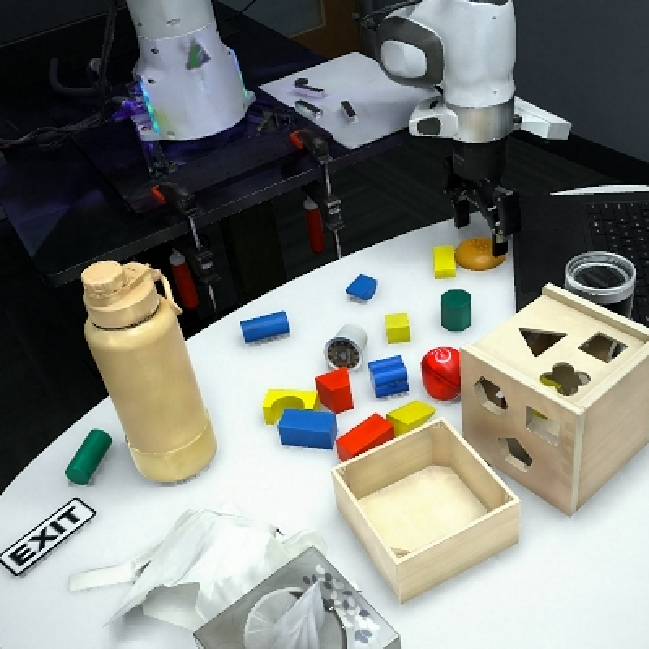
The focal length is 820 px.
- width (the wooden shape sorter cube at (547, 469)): 20 cm
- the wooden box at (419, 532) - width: 14 cm
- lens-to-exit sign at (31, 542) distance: 85 cm
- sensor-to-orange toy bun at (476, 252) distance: 114 cm
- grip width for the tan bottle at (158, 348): 9 cm
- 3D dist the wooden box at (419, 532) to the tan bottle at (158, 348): 31 cm
